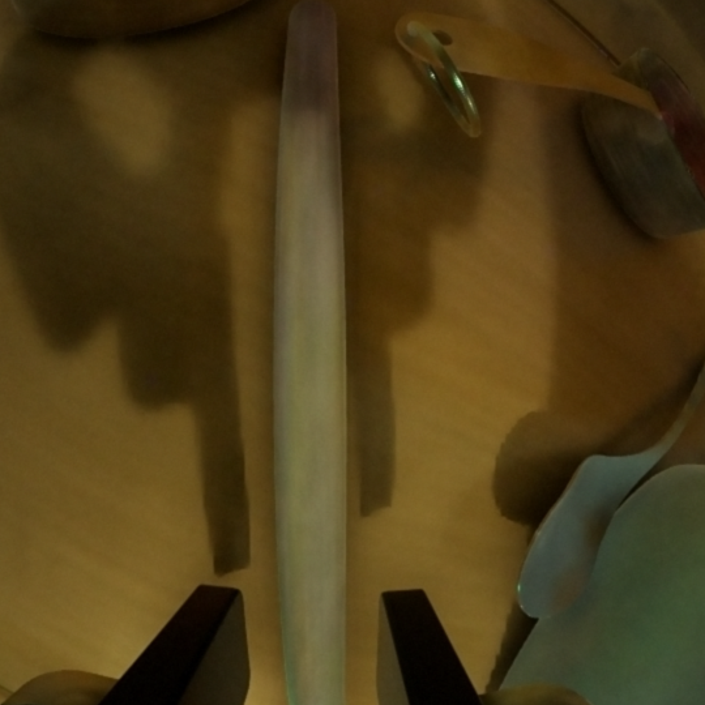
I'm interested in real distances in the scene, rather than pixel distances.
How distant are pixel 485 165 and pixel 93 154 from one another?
9.4 cm

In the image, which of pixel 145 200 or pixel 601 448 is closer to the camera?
pixel 145 200

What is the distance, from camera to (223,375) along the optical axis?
71mm

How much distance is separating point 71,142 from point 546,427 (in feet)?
0.426

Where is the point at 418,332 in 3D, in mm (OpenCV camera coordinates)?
(14, -4, 84)

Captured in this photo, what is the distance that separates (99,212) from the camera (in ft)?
0.211

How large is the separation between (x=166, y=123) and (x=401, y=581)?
11.1 centimetres

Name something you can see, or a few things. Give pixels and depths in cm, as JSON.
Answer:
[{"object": "measuring cup", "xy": [639, 174], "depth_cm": 10.1}, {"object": "silver spoon", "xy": [581, 518], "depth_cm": 9.5}]

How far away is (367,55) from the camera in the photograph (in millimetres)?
87

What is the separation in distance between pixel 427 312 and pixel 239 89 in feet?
0.216

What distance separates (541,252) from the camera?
9.9cm

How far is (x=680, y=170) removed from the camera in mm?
87

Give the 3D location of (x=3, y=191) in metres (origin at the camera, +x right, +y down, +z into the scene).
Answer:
(-0.071, -0.034, 0.057)

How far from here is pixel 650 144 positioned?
0.090 meters

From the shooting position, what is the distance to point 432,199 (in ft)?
0.291

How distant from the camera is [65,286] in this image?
0.061 metres

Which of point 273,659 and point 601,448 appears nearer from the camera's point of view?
point 273,659

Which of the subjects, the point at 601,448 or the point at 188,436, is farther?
the point at 601,448
